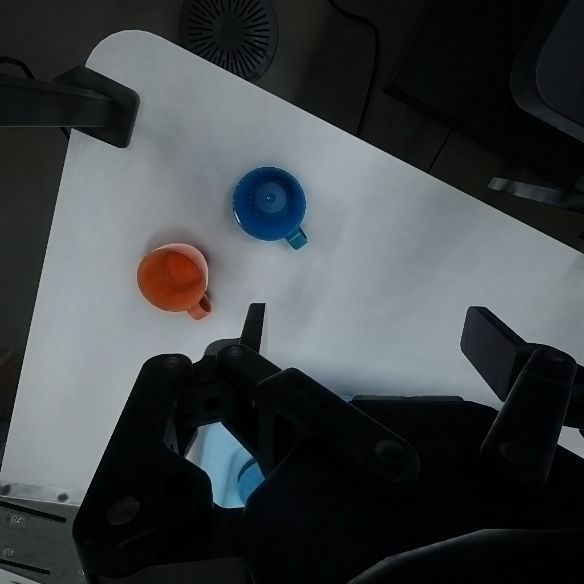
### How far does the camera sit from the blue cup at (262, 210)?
Along the camera's viewing axis, the blue cup at (262, 210) is 33.8 cm out.

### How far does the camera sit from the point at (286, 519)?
Along the camera's viewing axis, the point at (286, 519) is 6.7 cm out.

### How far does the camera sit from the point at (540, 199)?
Along the camera's viewing axis, the point at (540, 199) is 45.5 cm out.

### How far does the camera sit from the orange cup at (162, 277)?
Along the camera's viewing axis, the orange cup at (162, 277) is 35.6 cm out.

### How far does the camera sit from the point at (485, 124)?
Along the camera's viewing axis, the point at (485, 124) is 73.4 cm out.

